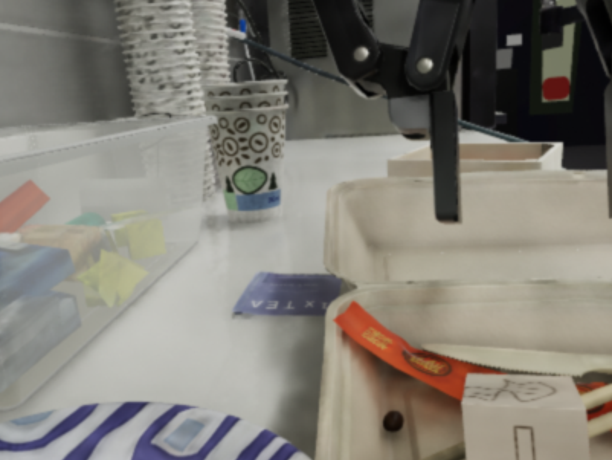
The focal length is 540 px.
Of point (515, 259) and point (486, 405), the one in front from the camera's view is point (486, 405).
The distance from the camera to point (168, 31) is 24.0 in.
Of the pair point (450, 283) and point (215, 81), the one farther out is point (215, 81).
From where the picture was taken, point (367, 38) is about 6.3 in away.
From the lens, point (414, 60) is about 6.1 in away.
